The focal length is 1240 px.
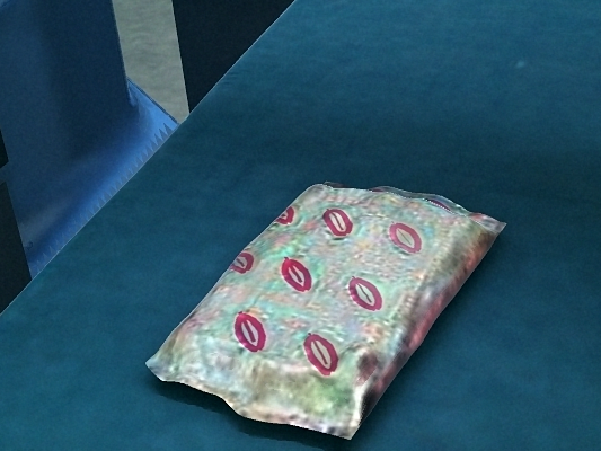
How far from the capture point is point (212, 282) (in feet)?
1.744

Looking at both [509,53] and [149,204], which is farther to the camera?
[509,53]

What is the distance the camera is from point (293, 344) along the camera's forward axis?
18.22 inches

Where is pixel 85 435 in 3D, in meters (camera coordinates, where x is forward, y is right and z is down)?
(0.461, -0.080, 0.079)

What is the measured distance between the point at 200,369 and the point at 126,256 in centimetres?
10.1

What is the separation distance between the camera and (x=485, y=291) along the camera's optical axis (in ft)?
1.676

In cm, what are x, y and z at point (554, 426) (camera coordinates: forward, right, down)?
(44.5, 9.1, 7.2)

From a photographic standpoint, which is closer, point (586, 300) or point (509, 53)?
point (586, 300)

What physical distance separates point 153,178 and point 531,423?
0.240 meters

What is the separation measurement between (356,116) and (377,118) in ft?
0.036

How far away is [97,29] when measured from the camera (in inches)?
34.33

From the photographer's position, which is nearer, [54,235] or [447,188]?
[447,188]

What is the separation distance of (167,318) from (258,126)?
0.155 meters

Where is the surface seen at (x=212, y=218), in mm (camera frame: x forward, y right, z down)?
(572, -41, -3)

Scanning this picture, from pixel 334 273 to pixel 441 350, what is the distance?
0.053 metres

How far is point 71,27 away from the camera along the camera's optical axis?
0.841 meters

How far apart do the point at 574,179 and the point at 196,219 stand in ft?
0.577

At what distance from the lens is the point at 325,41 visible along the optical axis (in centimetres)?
70.8

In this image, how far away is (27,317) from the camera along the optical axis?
0.523 m

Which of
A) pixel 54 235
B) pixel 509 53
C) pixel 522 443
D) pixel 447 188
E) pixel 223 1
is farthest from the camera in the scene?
pixel 223 1

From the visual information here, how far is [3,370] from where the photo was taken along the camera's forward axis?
1.627ft

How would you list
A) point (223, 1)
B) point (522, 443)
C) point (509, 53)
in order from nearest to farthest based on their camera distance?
point (522, 443) < point (509, 53) < point (223, 1)

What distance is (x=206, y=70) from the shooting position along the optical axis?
1.002m
